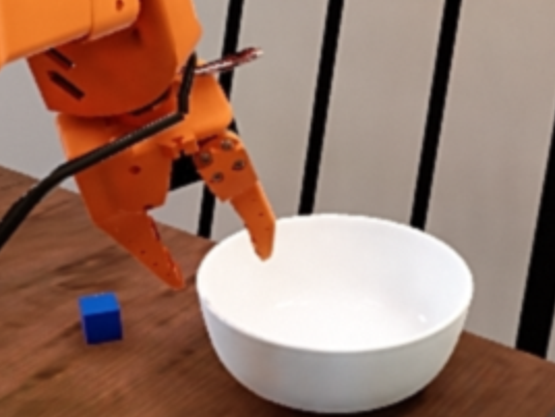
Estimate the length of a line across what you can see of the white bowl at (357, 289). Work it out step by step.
Physical span ≈ 12.2 cm
Edges: (202, 314), (465, 314)
Apparent span = 465 - 202 = 263 px
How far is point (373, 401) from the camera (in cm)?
46.4
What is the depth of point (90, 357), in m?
0.530
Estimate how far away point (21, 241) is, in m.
0.641
